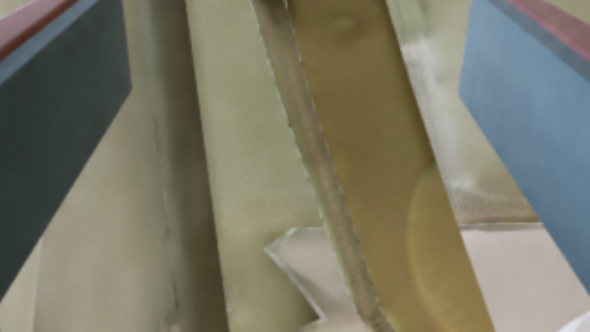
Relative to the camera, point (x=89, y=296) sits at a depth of 257 millimeters.
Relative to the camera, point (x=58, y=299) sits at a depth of 236 millimeters.
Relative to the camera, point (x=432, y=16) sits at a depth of 278 millimeters.
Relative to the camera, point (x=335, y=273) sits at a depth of 267 millimeters.
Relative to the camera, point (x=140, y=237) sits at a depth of 306 millimeters.
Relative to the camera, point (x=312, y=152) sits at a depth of 136 millimeters.
